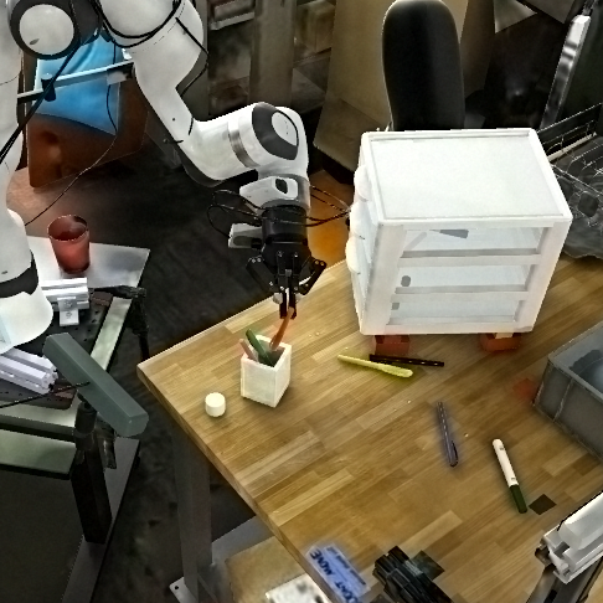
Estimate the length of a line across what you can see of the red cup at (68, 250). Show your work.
Actual size ≈ 11.9 cm
Opposite edges: (67, 215), (70, 274)
Apparent size = √((70 - 67)² + (274 - 215)²) = 59 px
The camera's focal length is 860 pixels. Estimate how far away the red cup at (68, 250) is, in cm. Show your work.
Depth = focal length × actual size / apparent size = 860 × 11.9 / 59 = 173.5 cm
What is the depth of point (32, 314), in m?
1.556
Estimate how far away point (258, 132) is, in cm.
132.4
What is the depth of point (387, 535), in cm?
133.9
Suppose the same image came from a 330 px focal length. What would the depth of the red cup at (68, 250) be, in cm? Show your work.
Depth = focal length × actual size / apparent size = 330 × 11.9 / 59 = 66.6 cm
